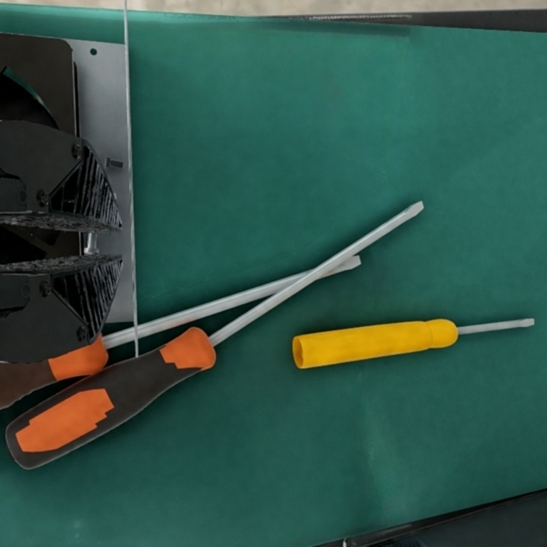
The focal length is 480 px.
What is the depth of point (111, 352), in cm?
25.0
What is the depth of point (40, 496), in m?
0.244
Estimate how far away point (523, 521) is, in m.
0.309
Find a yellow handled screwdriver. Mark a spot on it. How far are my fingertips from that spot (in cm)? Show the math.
Where the fingertips would meet: pixel (111, 243), depth ≈ 20.2 cm
Yellow handled screwdriver: pixel (365, 348), depth ≈ 27.2 cm
Forward = object depth - fingertip depth = 27.2 - 20.2 = 7.0 cm
Right of the fingertips ≈ 12.1 cm
Down from the fingertips ≈ 5.5 cm
Distance = √(forward² + right² + down²) = √(7.0² + 12.1² + 5.5²) = 15.0 cm
